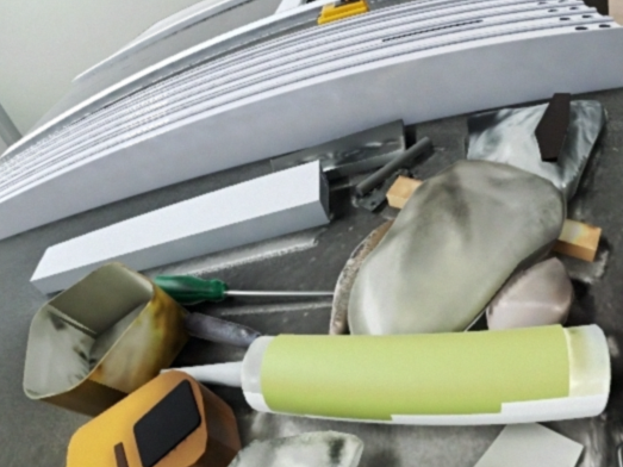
point x=139, y=193 vs the green sealant cartridge at x=409, y=379, which is further away
Return JSON.
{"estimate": "point x=139, y=193"}

How far from the camera would you say point x=61, y=285 is in metres? Return JSON.
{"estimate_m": 0.463}

Please tell me the depth of point x=515, y=408 as seen from the camera. Report lengths in metres. Return JSON.
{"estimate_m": 0.167}

How far is point x=282, y=79 from where the picture was taken in metres? Return JSON.
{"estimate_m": 0.482}

how far the green sealant cartridge at x=409, y=379 from point x=112, y=391
Report lengths in metres. Return JSON.
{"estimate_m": 0.225}

Point x=112, y=391 or point x=480, y=259: which one is farther away from the camera? Return JSON.
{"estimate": "point x=112, y=391"}

Please tell me the depth of point x=299, y=385 as seen from the camera. Report lengths in metres. Return JSON.
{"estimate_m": 0.213}

How far is point x=282, y=79 from point x=61, y=285 in metres? Return JSON.
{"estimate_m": 0.396}

